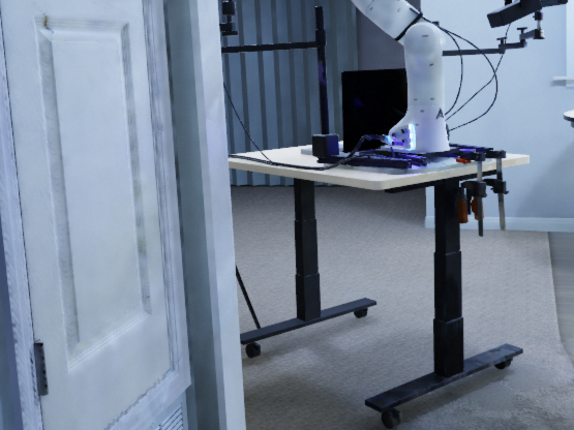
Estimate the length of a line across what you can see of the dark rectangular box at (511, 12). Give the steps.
Real span ≈ 15.9 cm
Opposite edges: (489, 22), (539, 0)
Span in pixels = √((539 - 489)² + (22 - 0)²) = 55 px
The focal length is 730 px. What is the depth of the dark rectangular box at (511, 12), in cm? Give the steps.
Distance = focal length · real span / span in pixels = 730 · 15.9 / 55 = 211.0 cm
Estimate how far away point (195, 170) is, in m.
1.685
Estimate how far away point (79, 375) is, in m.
1.313
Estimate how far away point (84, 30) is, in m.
1.354
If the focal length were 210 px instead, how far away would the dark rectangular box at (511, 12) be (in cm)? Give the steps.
Distance = focal length · real span / span in pixels = 210 · 15.9 / 55 = 60.7 cm
